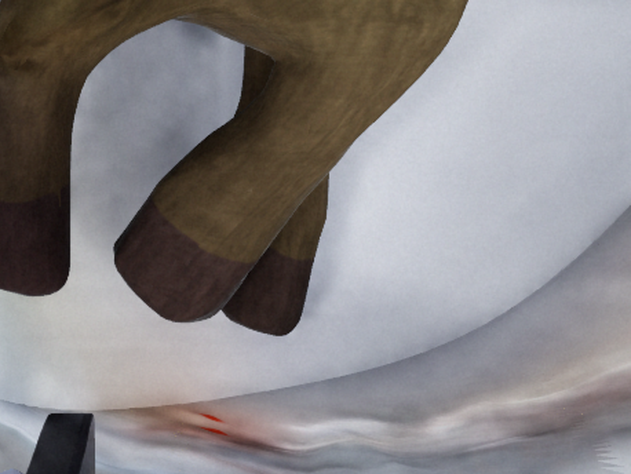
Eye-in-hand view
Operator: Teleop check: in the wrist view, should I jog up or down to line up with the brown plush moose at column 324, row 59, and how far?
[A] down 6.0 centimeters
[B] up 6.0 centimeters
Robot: [B] up 6.0 centimeters
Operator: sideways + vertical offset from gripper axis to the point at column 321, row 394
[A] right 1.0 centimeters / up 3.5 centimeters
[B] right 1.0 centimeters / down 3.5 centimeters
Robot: [B] right 1.0 centimeters / down 3.5 centimeters
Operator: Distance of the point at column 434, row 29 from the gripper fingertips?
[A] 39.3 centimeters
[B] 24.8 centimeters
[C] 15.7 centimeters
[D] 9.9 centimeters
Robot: [D] 9.9 centimeters
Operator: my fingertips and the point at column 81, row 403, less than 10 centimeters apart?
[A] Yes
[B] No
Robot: [B] No
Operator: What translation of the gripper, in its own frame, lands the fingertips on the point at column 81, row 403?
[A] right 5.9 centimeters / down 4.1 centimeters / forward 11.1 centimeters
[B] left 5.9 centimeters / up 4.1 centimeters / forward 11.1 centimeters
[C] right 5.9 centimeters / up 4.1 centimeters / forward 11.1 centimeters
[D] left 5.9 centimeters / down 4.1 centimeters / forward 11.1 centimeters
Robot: [D] left 5.9 centimeters / down 4.1 centimeters / forward 11.1 centimeters
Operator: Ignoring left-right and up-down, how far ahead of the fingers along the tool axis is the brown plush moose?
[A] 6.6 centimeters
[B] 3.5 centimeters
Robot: [A] 6.6 centimeters
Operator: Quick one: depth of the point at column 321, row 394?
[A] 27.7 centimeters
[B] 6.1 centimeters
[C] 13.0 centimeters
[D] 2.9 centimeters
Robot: [A] 27.7 centimeters
